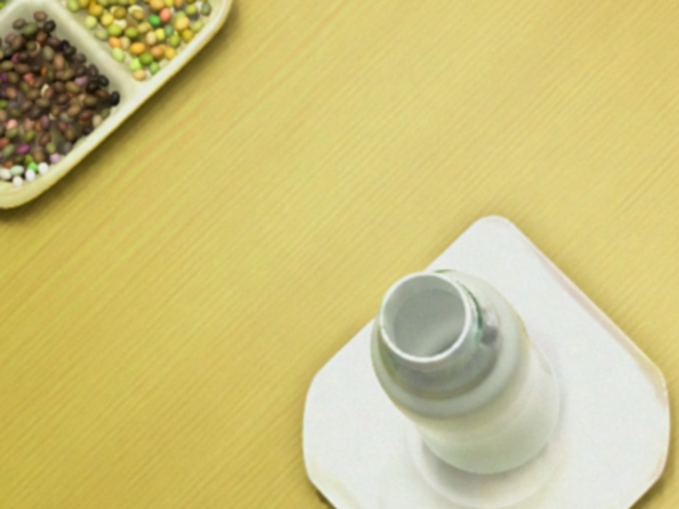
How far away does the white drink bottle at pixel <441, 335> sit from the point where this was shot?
1092mm.
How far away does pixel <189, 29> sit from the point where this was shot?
1183mm.
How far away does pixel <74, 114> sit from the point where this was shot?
1173mm.
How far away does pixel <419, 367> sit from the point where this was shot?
936mm.
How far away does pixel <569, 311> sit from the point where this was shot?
1115mm.
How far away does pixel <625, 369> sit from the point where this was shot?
1104mm.
